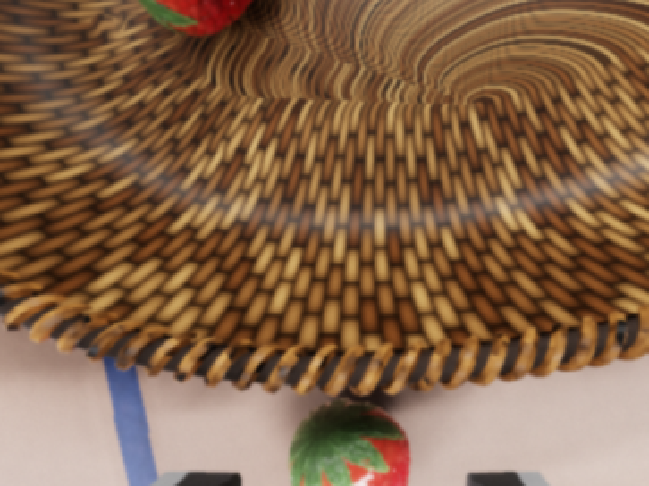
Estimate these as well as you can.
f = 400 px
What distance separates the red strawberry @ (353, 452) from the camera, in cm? About 8.7 centimeters from the camera.
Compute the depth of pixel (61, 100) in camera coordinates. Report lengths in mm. The camera is 129 millimeters from pixel (61, 100).
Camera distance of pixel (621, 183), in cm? Estimated at 10.3 centimeters.
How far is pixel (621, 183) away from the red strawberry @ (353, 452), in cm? Around 10.3 centimeters.
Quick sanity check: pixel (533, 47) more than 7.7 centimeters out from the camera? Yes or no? yes
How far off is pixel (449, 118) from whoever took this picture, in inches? I'd say 4.5 inches.
